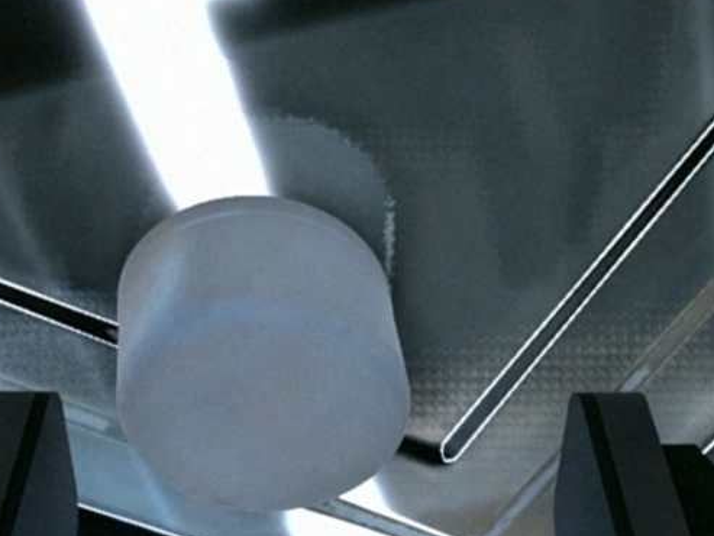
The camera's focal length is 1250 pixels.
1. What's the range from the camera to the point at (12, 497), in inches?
Around 4.5 in.
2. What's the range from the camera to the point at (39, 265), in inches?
Around 5.6 in.
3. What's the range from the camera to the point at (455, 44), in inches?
Around 5.0 in.
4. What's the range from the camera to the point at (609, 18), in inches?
Around 5.0 in.
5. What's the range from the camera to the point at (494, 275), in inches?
Around 5.7 in.
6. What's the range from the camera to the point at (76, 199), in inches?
Around 5.4 in.
